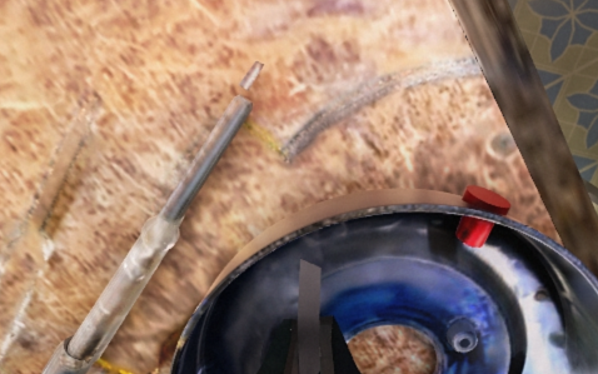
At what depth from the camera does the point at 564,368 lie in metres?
0.166

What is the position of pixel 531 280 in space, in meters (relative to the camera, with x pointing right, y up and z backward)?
(0.085, -0.034, -0.155)

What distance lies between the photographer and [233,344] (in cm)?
16.6

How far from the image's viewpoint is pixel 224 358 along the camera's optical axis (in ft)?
0.551

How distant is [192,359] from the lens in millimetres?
157

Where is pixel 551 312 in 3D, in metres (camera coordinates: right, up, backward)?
(0.095, -0.047, -0.159)

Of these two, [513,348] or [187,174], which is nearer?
[187,174]

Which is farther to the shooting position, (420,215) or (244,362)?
(244,362)

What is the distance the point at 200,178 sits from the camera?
0.433 ft

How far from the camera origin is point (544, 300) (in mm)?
158

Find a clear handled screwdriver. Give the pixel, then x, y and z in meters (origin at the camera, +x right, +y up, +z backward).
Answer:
(124, 288), at (-0.057, -0.033, -0.144)

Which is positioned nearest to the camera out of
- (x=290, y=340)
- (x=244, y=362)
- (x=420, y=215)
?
(x=290, y=340)

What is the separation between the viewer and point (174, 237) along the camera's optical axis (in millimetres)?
141

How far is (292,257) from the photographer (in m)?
0.152

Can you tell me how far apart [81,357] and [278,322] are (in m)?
0.067

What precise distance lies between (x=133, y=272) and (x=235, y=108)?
0.064 metres

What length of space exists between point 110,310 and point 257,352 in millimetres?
53

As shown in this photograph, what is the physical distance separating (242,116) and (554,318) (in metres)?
0.138
